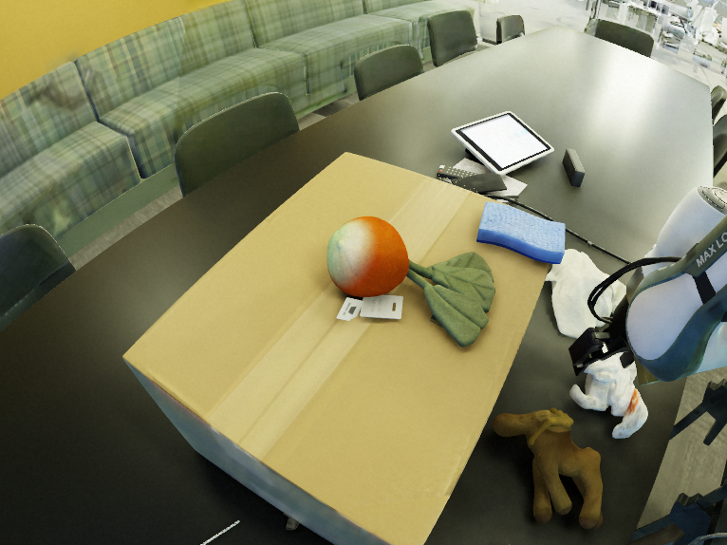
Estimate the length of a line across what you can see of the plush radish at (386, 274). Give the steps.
True size ≈ 18.4 cm
Edges: (326, 261), (493, 298)
Size in pixels = √((493 - 326)² + (298 - 261)²) = 171 px
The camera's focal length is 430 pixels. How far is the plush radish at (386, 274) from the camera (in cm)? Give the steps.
Depth = focal length · true size / size in pixels = 430 · 18.4 / 171 = 46.3 cm
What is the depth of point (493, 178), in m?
1.03
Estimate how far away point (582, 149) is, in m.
1.21
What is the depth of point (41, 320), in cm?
78.9
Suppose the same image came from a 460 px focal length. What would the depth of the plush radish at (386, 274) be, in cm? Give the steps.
Depth = focal length · true size / size in pixels = 460 · 18.4 / 171 = 49.5 cm
